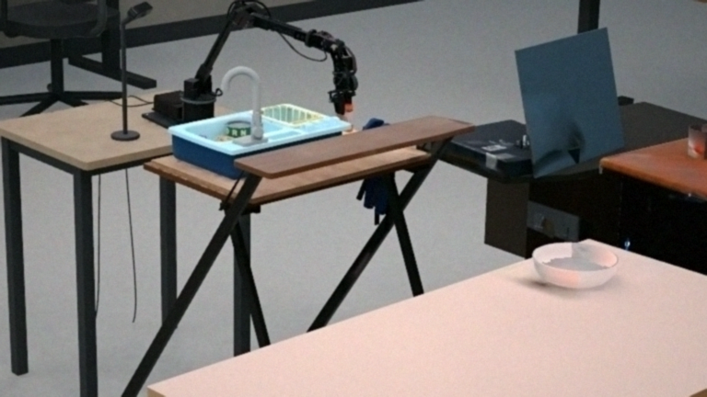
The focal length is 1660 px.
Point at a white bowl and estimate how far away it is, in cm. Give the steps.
Position in the image: (582, 271)
Edges: (533, 265), (616, 265)
Span in the image = 616 - 533 = 83 px
Physical span ≈ 16.6 cm
Distance = focal length * physical span / span in the image = 1660 * 16.6 / 83 = 332.0 cm
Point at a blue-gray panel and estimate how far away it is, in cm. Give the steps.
Position in the image: (590, 126)
Edges: (514, 51), (546, 174)
Span in the image = sqrt((546 - 514)^2 + (174 - 51)^2) = 127 px
Physical span ≈ 33.4 cm
Distance = focal length * physical span / span in the image = 1660 * 33.4 / 127 = 436.6 cm
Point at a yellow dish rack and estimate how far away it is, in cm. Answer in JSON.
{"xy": [313, 118], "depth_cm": 417.8}
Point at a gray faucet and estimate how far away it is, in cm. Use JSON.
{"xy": [255, 127], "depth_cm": 392.3}
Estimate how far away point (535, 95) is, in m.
4.332
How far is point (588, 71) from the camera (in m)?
4.511
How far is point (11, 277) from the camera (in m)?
4.580
